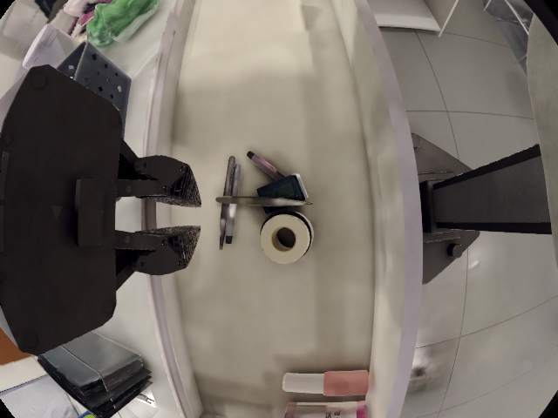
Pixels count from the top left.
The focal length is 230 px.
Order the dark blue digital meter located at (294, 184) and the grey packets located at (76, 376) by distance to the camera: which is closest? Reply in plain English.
Of the two, the dark blue digital meter located at (294, 184) and the grey packets located at (76, 376), the one nearest the camera is the grey packets.
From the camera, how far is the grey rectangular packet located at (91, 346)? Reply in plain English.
The camera is separated from the grey rectangular packet located at (91, 346) by 139 mm.
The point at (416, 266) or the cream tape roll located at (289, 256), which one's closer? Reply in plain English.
When the cream tape roll located at (289, 256) and the point at (416, 266) are compared by distance to the camera, the closer is the point at (416, 266).
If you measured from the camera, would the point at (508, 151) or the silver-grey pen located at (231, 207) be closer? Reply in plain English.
The point at (508, 151) and the silver-grey pen located at (231, 207) differ in depth, and the closer of them is the silver-grey pen located at (231, 207).
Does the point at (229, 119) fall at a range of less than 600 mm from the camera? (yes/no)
Yes
